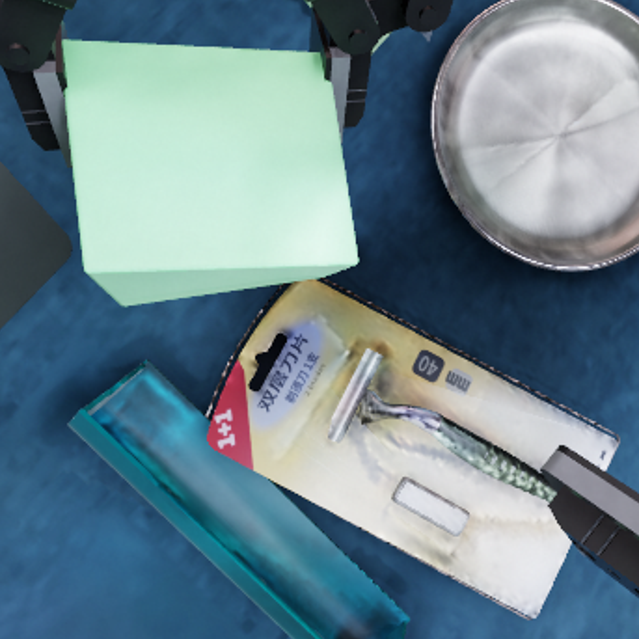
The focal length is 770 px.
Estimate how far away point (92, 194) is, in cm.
18.8
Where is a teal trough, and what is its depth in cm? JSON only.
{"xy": [246, 513], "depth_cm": 34.8}
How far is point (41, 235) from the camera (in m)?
0.333
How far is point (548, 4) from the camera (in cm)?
37.9
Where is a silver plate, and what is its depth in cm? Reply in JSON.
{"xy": [533, 95], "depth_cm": 38.3}
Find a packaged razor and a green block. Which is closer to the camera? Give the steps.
Packaged razor: pixel (475, 498), depth ≈ 36.5 cm
Green block: pixel (246, 140), depth ≈ 20.2 cm
Compare the depths: 20.2 < 36.5
Closer to the camera: green block
